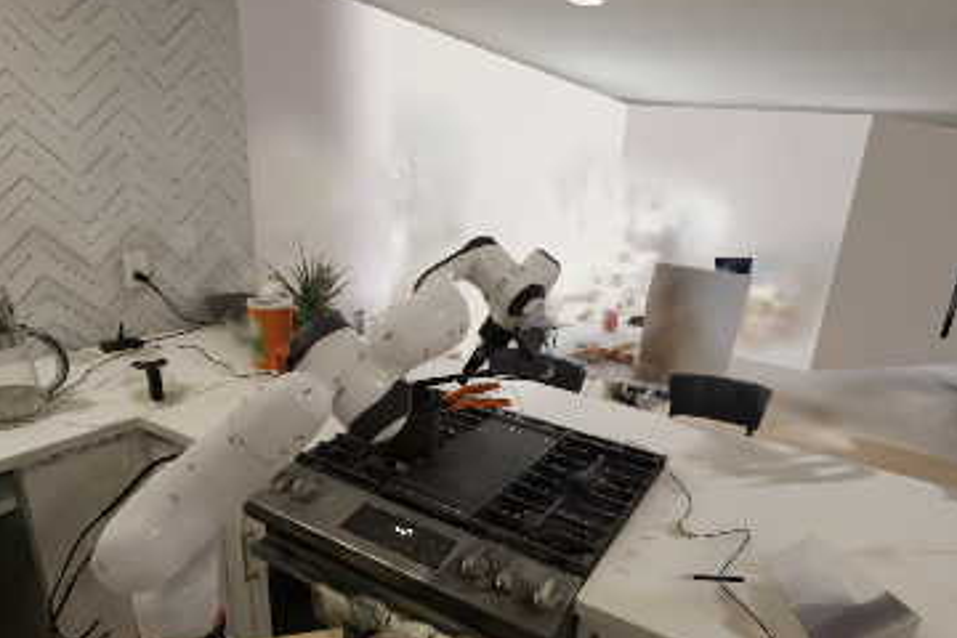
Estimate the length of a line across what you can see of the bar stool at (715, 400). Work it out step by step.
True size ≈ 31.0 cm
Edges: (670, 389), (765, 412)
Size in pixels = √((765 - 670)² + (412 - 389)²) = 98 px
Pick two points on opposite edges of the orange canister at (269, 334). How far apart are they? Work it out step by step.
True size ≈ 24.3 cm
Edges: (269, 295), (269, 368)
Size in pixels = 368 - 295 = 73 px
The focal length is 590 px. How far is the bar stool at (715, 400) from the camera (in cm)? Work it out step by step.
Distance = focal length × true size / size in pixels = 590 × 31.0 / 98 = 186.6 cm
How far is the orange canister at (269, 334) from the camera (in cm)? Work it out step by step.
Distance = focal length × true size / size in pixels = 590 × 24.3 / 73 = 196.4 cm
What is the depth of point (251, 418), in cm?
79.4
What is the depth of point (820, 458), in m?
1.683
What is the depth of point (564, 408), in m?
1.867
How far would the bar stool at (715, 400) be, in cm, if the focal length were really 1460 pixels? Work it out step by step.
Distance = focal length × true size / size in pixels = 1460 × 31.0 / 98 = 461.8 cm
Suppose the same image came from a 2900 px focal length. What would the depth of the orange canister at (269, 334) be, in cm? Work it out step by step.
Distance = focal length × true size / size in pixels = 2900 × 24.3 / 73 = 965.3 cm
